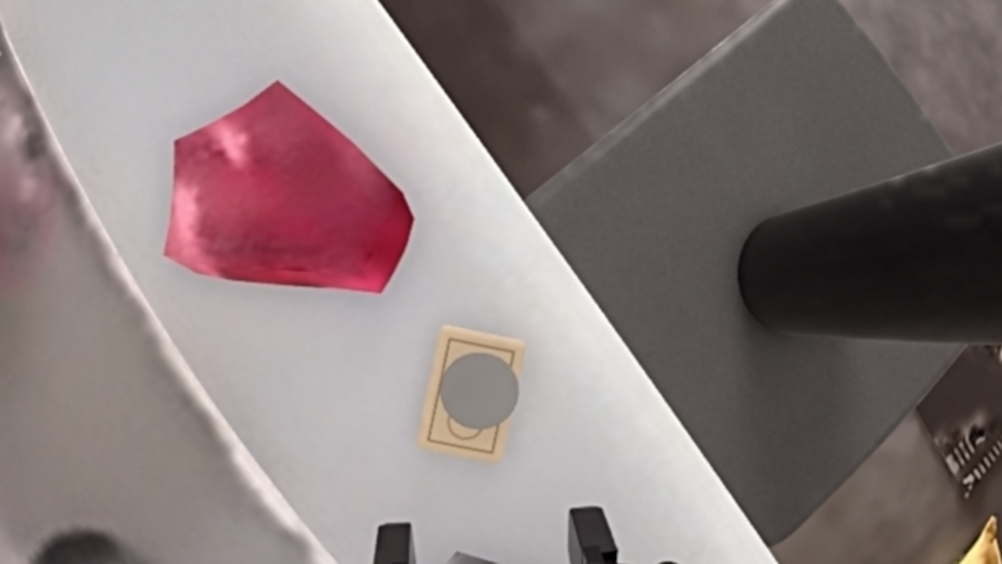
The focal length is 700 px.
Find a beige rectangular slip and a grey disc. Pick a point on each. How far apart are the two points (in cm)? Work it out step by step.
Beige rectangular slip: pixel (447, 349), depth ~ 20.1 cm
Grey disc: pixel (476, 406), depth ~ 19.7 cm
Difference in the image plane ~ 1.8 cm
Depth difference = 20.1 - 19.7 = 0.4 cm
Distance = sqrt(difference in the image plane**2 + depth difference**2) = sqrt(1.8**2 + 0.4**2) = 1.8 cm
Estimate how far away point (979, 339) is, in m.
0.357
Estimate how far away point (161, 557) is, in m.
0.192
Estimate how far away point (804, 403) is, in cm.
66.6
